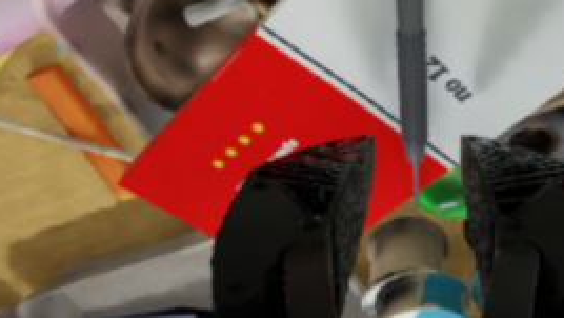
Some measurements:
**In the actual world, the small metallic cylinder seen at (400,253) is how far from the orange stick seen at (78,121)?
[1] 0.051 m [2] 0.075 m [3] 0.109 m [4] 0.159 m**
4

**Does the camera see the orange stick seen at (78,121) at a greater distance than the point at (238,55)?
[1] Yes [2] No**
1

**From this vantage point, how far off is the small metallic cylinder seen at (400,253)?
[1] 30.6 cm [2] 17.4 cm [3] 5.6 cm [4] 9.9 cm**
1

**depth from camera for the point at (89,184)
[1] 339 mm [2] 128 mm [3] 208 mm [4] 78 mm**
1

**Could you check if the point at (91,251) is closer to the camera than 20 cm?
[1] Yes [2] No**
2

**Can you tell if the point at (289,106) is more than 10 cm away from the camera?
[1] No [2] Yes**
2

